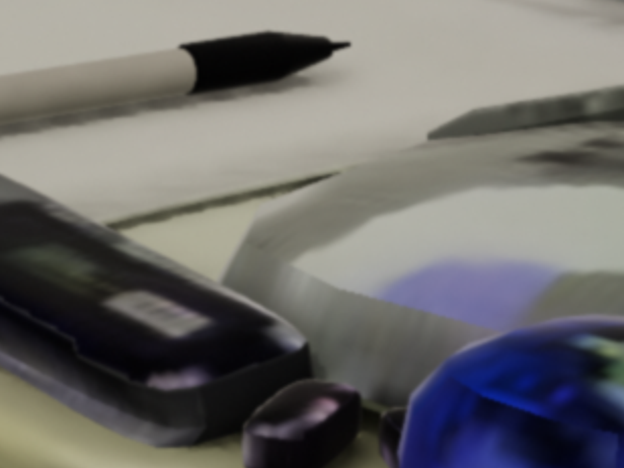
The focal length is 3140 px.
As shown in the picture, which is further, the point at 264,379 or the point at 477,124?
the point at 477,124

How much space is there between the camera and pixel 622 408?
334mm

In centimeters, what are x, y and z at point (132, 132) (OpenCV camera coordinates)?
(-3.3, -1.8, 57.0)

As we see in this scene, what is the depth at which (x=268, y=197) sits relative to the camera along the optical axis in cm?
53.7

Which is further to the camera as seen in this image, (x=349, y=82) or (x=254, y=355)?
(x=349, y=82)

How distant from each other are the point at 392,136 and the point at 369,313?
0.158 metres

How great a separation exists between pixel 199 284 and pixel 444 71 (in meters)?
0.193

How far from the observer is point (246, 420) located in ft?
1.361

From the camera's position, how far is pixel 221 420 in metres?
0.412

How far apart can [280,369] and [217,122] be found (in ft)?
0.550

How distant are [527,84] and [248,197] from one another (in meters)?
0.098

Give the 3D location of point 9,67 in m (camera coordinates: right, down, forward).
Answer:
(-0.060, -0.033, 0.620)

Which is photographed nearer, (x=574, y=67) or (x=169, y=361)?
(x=169, y=361)

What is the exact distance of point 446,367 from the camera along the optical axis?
0.353m

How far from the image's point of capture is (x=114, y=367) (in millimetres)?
418

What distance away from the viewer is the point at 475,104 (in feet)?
1.961

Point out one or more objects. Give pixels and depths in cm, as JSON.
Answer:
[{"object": "small dark rounded block", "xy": [296, 442], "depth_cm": 39.4}]

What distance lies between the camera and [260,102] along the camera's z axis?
0.596 metres
